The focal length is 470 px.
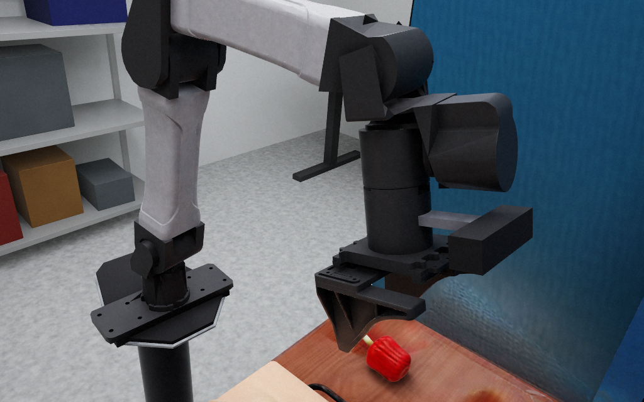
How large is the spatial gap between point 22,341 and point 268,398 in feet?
5.180

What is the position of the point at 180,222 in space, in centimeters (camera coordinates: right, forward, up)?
(-18.1, 60.7, -2.7)

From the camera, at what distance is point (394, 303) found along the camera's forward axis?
1.176ft

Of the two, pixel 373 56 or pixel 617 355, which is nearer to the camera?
pixel 373 56

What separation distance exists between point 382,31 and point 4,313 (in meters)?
1.964

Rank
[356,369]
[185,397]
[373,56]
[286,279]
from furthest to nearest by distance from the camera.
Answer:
1. [286,279]
2. [185,397]
3. [356,369]
4. [373,56]

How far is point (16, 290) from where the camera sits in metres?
1.901

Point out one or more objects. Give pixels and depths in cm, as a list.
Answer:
- red toy bell pepper (387, 354): 63.1 cm

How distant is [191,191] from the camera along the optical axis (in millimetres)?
597

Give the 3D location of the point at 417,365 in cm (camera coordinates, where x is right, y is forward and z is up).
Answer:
(13.4, 66.7, -23.1)

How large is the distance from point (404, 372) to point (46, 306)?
5.540 feet

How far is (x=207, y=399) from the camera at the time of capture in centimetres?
150.9

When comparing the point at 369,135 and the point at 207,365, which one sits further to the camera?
the point at 207,365

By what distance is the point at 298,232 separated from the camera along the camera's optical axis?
96.32 inches

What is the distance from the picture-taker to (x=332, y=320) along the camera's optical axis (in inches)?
17.06

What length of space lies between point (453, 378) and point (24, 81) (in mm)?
1961

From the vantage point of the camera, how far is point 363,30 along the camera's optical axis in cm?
35.5

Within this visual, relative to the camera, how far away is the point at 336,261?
418 mm
